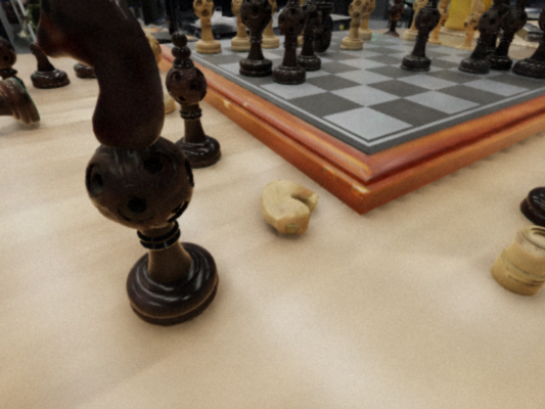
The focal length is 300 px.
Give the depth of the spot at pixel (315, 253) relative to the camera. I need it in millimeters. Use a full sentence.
The distance from the camera to the spot at pixel (315, 253) is 125 mm.

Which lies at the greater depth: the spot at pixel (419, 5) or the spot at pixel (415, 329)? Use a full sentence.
As for the spot at pixel (419, 5) and the spot at pixel (415, 329), the farther away is the spot at pixel (419, 5).

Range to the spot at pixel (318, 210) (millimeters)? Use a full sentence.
Measured from the camera, the spot at pixel (318, 210) is 148 mm away.

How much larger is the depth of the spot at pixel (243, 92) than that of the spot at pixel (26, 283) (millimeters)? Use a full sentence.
The camera's distance to the spot at pixel (243, 92) is greater than its distance to the spot at pixel (26, 283) by 123 mm.

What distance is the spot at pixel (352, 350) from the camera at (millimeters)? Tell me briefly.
The spot at pixel (352, 350) sits 92 mm from the camera.

